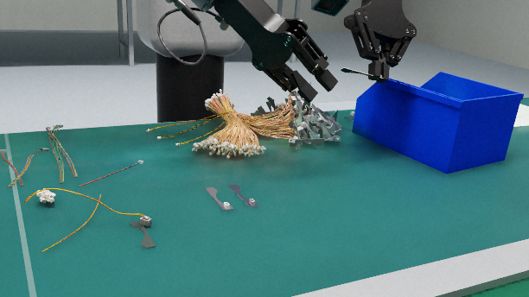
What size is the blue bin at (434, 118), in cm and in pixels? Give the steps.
Real size: about 21.6 cm
Opposite edges: (357, 99), (509, 140)
Apparent size = sqrt((509 - 357)^2 + (140 - 99)^2) = 157 px
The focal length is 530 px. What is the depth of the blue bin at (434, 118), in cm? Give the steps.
Depth = focal length * real size / apparent size = 530 * 21.6 / 157 = 72.9 cm
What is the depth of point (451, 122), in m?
0.65
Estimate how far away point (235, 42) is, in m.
0.97
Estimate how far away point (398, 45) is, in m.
0.64
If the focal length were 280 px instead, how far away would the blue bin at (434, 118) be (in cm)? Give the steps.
Depth = focal length * real size / apparent size = 280 * 21.6 / 157 = 38.5 cm
